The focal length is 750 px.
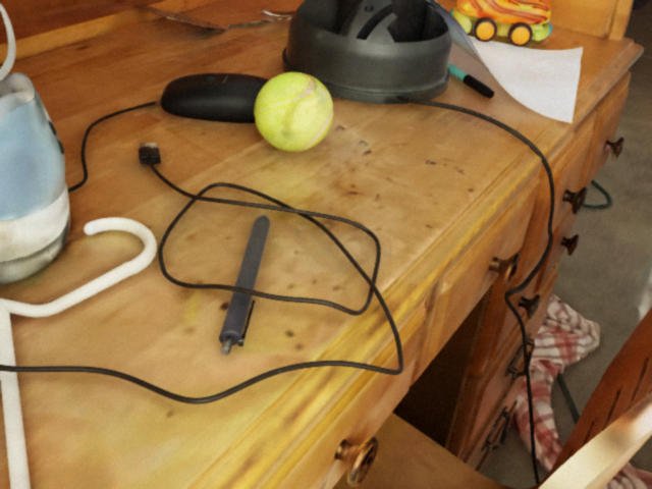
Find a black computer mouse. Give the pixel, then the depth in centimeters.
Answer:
(239, 106), 63.2 centimeters

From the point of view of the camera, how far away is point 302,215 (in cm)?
50.8

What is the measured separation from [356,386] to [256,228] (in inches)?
4.69

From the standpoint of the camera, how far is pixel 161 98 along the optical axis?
641mm

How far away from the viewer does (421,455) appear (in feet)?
2.705

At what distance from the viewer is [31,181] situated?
1.336ft

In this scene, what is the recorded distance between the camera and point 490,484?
2.603ft

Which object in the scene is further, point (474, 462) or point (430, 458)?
point (474, 462)

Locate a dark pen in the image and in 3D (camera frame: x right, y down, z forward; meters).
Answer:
[251, 269], at (-0.045, 0.015, 0.446)

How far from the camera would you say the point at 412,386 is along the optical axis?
0.945m

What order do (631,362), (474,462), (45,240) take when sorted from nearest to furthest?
1. (45,240)
2. (631,362)
3. (474,462)

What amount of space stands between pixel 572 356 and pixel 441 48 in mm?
1015

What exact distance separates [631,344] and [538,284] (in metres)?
0.383

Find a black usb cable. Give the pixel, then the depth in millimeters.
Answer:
(153,157), 557 millimeters

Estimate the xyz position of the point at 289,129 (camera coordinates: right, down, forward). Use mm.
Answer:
(-28, -87, 572)

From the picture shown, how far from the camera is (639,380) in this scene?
1.797ft

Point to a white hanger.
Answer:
[115,277]

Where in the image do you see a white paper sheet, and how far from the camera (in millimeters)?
(554,92), 784 millimeters

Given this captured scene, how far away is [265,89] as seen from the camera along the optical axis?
580 mm

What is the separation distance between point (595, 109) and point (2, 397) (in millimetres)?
730

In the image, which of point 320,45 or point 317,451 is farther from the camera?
point 320,45

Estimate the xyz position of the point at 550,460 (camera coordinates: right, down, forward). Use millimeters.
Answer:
(391, 377, 1304)

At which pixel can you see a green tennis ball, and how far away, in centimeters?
(302,126), 57.2 centimeters
